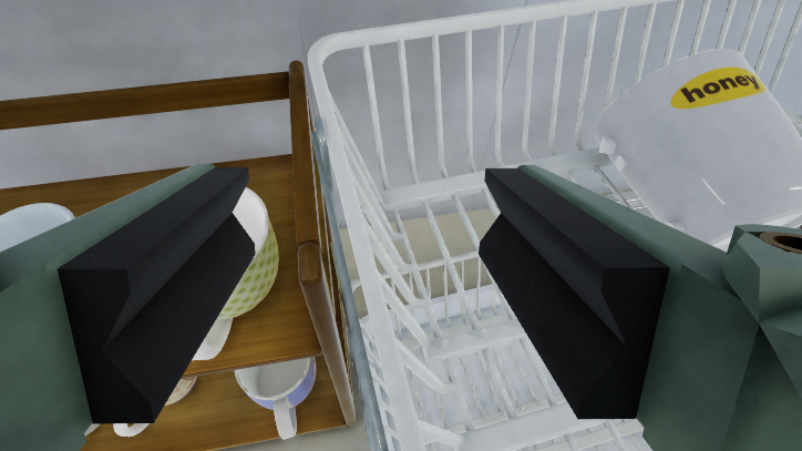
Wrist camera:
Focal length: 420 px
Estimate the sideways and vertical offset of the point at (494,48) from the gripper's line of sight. Right: 14.3 cm, up: 5.5 cm
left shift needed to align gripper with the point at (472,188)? No
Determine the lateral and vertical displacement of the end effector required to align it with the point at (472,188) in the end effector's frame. Right: 7.0 cm, down: 4.5 cm
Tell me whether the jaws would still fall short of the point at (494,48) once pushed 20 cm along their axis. Yes
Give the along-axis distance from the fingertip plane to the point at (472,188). 17.1 cm
